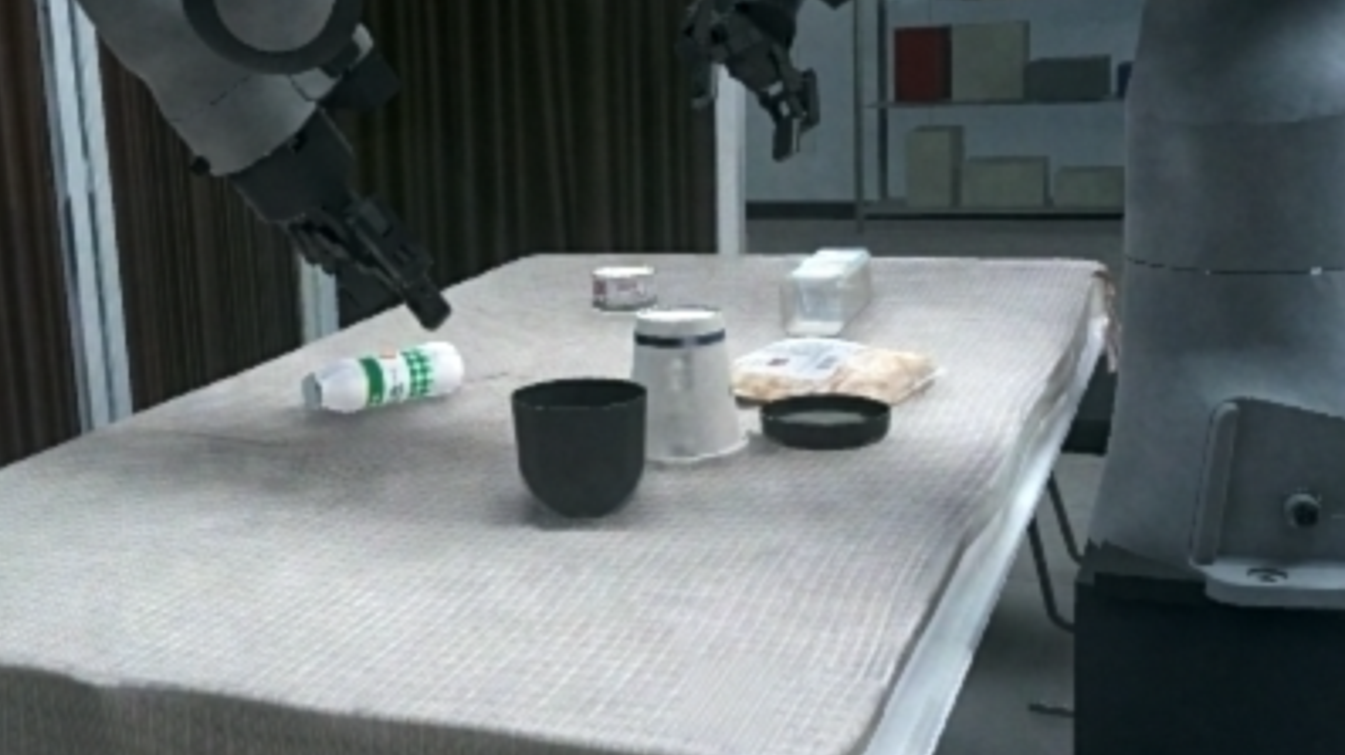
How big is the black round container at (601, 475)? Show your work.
True size: about 7.2 cm
Opposite edges: (514, 448), (647, 448)
Apparent size = 647 - 514 = 133 px
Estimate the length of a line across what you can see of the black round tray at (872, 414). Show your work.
True size: about 8.0 cm
Opposite edges: (758, 421), (891, 421)
Apparent size = 891 - 758 = 133 px
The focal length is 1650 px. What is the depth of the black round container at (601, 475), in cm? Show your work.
Distance from the camera = focal length * true size / apparent size = 1650 * 7.2 / 133 = 89.3 cm
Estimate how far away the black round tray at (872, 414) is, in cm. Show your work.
Distance from the camera = focal length * true size / apparent size = 1650 * 8.0 / 133 = 99.2 cm
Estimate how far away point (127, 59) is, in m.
1.00
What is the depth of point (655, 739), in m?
0.62
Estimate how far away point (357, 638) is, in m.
0.74
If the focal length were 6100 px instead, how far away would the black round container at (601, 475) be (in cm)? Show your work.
Distance from the camera = focal length * true size / apparent size = 6100 * 7.2 / 133 = 330.2 cm
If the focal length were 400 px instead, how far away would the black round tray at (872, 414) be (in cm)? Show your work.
Distance from the camera = focal length * true size / apparent size = 400 * 8.0 / 133 = 24.1 cm
